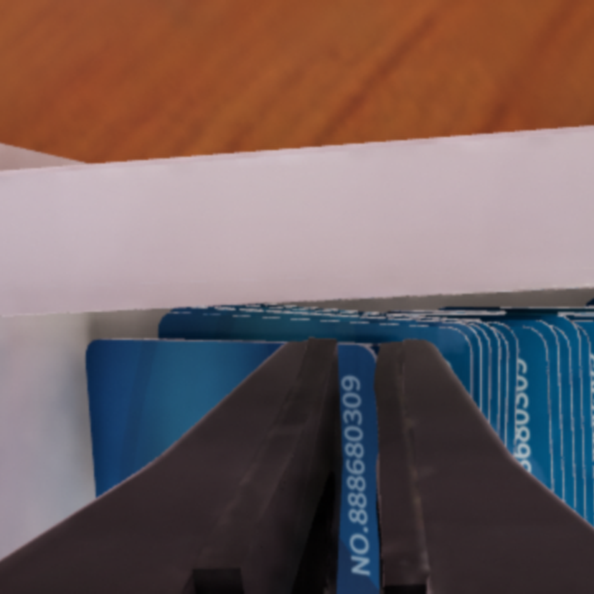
Looking down the gripper's axis, how far ahead of the tips is point column 570, row 98? Tell me briefly.
51 millimeters forward.
Figure out whether point column 570, row 98 lies left or right of the hand. Tell me briefly.
That's right.
What distance along the pointing axis separates the jaws from point column 185, row 408? Tell me briefly.
Point column 185, row 408: 24 millimeters.
What's the sideways correction so the jaws line up with point column 185, row 408? Tell me briefly.
About 28 millimeters to the left.
